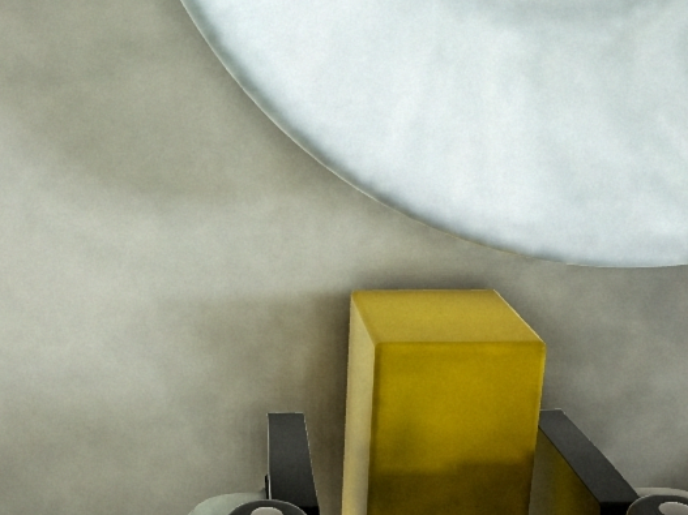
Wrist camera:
Q1. how far away is pixel (x=407, y=35) from the camera in this shot
Answer in a sentence.
A1. From the viewpoint of this photo, pixel (x=407, y=35) is 139 millimetres away.

Q2. which is deeper pixel (x=619, y=141) or pixel (x=39, y=347)
Answer in a sentence.
A2. Between pixel (x=619, y=141) and pixel (x=39, y=347), the more distant from the lens is pixel (x=39, y=347).

Q3. For this image, determine the depth of pixel (x=612, y=22). Answer in a sentence.
A3. The distance between the lens and pixel (x=612, y=22) is 154 millimetres.

Q4. Depth reading at pixel (x=125, y=393)? Answer in a sentence.
A4. The picture puts pixel (x=125, y=393) at a depth of 169 millimetres.

